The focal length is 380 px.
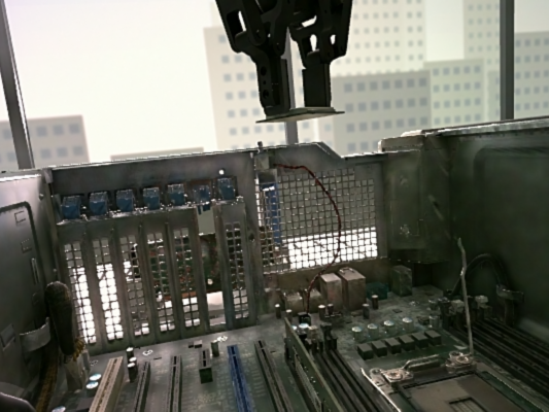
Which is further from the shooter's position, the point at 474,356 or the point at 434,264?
the point at 434,264

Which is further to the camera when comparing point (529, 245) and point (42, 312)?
point (529, 245)

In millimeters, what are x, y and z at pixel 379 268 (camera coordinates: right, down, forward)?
(100, 59, 362)

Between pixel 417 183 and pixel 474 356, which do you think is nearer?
pixel 474 356

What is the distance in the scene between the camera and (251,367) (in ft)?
0.853

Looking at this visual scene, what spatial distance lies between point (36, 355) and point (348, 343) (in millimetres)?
212

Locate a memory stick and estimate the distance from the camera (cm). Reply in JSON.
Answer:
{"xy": [304, 363], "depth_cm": 21.6}

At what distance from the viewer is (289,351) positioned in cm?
25.3

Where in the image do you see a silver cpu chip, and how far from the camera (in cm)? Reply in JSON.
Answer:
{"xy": [309, 113], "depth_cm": 26.3}

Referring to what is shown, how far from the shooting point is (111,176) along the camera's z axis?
0.299m

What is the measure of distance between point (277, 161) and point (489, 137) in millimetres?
163

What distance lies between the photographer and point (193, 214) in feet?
0.980

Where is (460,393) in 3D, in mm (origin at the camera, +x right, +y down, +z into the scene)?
(104, 105, 215)

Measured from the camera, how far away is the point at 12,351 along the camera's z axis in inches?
8.11

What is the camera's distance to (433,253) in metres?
0.343

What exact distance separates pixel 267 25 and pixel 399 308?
0.830ft

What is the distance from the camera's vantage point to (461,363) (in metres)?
0.235

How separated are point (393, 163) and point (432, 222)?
0.062 m

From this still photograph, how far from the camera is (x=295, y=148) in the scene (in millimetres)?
331
